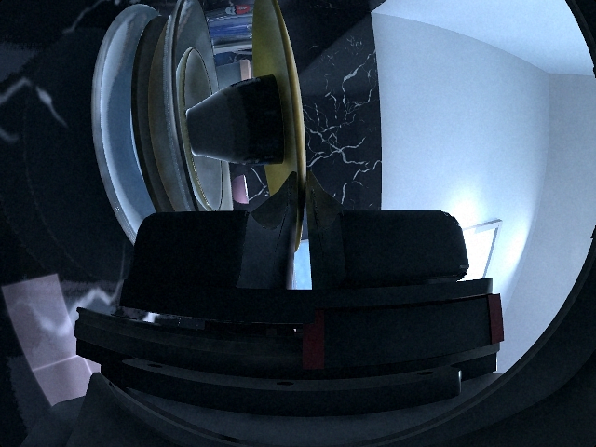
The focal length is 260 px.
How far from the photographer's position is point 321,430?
0.02 m

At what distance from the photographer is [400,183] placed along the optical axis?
1.04 meters

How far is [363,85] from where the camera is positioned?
84.7 centimetres

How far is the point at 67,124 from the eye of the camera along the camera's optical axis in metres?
0.09

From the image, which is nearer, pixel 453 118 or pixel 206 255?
pixel 206 255

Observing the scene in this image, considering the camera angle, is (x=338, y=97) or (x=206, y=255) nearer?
(x=206, y=255)

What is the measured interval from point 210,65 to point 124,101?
0.437ft

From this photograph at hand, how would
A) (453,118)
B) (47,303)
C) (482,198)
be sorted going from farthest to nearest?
(482,198), (453,118), (47,303)

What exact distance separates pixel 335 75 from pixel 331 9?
10.94 inches

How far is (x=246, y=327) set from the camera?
0.08m

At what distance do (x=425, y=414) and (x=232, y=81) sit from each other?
808mm

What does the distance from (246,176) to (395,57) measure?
30.29 inches

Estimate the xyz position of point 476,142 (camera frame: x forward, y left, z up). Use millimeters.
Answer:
(1037, -908, 415)

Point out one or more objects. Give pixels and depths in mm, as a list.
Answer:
- black cup (254, 139): 176 mm

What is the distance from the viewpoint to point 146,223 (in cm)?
3.7

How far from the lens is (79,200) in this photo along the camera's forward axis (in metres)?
0.10

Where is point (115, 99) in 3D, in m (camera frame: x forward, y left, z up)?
(0.127, 0.124, 0.084)

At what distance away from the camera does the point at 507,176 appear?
116.2 centimetres
